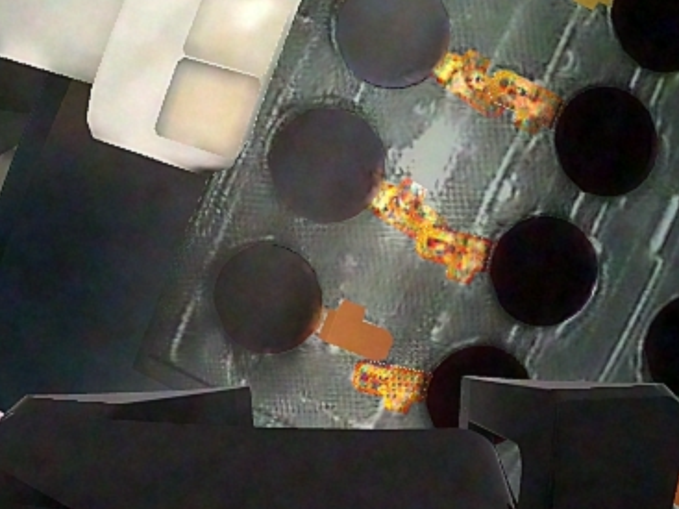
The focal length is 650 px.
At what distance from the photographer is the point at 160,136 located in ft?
0.68

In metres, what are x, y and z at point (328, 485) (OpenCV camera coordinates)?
(-0.001, 0.026, 0.069)

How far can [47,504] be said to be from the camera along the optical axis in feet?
0.23

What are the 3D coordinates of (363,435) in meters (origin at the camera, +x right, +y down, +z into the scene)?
(0.003, 0.022, 0.078)

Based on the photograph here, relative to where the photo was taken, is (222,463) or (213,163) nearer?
(222,463)

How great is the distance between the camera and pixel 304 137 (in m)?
0.23

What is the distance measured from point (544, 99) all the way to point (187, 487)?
0.20m

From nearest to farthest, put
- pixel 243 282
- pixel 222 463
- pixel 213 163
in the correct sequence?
pixel 222 463
pixel 213 163
pixel 243 282

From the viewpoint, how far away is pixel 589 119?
0.22 m

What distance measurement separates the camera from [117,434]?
0.260 feet

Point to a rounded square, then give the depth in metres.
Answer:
[191, 110], 0.205 metres

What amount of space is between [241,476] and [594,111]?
7.85 inches

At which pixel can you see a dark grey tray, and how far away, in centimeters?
(413, 121), 22.8 centimeters

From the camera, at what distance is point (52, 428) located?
0.262ft

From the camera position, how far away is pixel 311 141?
23.2 cm

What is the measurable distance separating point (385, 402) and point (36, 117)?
0.18m

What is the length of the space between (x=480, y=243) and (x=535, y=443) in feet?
0.49

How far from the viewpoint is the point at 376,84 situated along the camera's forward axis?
228 mm
